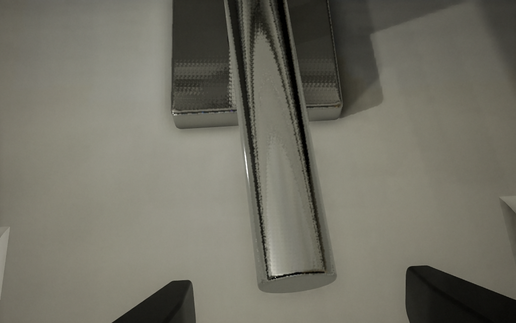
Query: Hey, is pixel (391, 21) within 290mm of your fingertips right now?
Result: Yes
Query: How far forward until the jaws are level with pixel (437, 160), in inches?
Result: 3.5in
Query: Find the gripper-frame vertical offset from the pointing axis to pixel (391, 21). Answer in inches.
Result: Up 2.2in
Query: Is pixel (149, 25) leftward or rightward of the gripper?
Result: Left
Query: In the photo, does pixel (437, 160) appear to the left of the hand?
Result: No
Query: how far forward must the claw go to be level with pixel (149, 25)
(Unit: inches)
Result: 5.1in
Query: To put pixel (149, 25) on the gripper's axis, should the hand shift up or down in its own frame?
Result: Up
